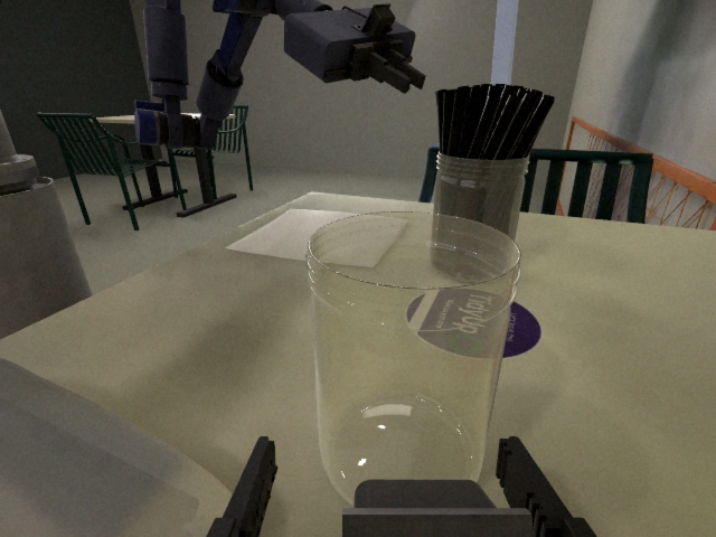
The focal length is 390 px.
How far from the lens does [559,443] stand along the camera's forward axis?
0.236 metres

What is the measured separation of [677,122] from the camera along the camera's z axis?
117.6 cm

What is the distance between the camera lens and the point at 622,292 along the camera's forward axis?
1.347ft

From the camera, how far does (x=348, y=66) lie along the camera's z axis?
46.6cm

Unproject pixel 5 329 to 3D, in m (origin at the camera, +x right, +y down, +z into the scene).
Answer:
(-0.485, 0.084, 0.530)

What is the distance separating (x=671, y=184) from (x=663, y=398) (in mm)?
1183

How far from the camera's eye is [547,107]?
36.0cm

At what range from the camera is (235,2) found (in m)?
0.520

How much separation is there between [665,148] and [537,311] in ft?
4.136

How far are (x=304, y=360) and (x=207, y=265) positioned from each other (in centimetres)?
23.4

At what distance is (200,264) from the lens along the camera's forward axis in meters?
0.480

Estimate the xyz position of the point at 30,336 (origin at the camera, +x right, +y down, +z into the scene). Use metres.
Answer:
(-0.289, 0.060, 0.341)

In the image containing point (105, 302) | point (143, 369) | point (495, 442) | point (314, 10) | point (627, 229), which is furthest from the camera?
point (627, 229)

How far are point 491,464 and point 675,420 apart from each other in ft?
0.441

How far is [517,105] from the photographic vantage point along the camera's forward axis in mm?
342

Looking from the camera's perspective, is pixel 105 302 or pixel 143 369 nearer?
pixel 143 369

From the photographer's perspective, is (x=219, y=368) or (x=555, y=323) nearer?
(x=219, y=368)

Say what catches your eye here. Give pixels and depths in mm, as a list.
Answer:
- clear jar [383,398]: 156 mm
- black straw [477,152]: 372 mm
- chair [638,208]: 860 mm
